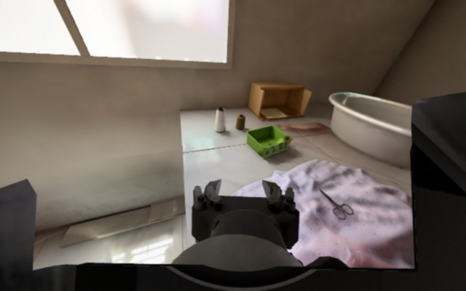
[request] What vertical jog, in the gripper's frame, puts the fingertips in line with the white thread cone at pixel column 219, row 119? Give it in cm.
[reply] The gripper's vertical error to the white thread cone at pixel column 219, row 119, expressed in its own frame, is 15.7cm up.
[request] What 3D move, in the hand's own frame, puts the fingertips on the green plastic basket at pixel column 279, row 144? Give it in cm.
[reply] It's 14.8cm to the right, 5.3cm up and 28.0cm forward in the gripper's frame.
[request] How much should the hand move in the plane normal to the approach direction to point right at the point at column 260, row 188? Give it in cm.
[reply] The sideways and vertical offset from the gripper's axis to the point at column 260, row 188 is 5.7cm to the right and 6.7cm down.
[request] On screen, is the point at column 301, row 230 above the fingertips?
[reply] No.
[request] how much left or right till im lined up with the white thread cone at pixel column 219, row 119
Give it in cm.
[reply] Just about 8.9cm to the left.
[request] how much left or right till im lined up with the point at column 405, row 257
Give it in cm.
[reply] Just about 32.6cm to the right.
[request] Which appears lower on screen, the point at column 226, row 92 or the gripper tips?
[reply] The gripper tips are lower in the frame.
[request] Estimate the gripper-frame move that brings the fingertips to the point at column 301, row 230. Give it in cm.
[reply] In the end effector's own frame, reaching the point at column 301, row 230 takes a move of 13.1cm to the right, 12.3cm down and 5.7cm forward.
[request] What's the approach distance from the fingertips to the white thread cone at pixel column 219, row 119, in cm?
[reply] About 36.2cm along the axis.
